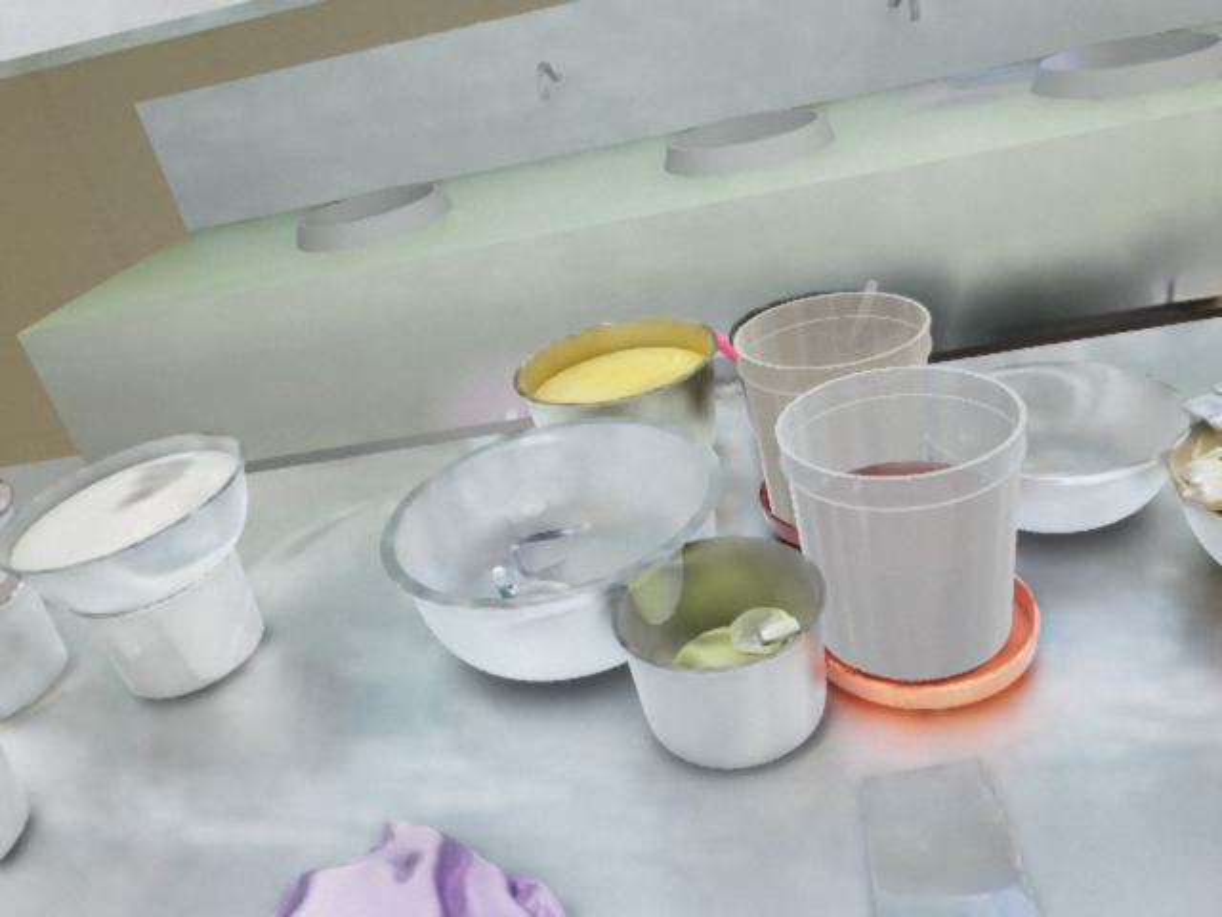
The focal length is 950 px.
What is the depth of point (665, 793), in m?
0.549
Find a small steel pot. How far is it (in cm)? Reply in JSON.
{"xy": [715, 713], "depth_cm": 52.9}
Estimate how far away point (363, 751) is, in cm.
63.3
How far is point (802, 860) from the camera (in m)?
0.492
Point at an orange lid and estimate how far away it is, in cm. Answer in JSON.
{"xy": [915, 696], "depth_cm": 55.7}
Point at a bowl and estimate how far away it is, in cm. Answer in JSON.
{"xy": [165, 539], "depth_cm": 65.2}
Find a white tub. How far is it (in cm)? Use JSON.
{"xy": [218, 642], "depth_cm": 72.7}
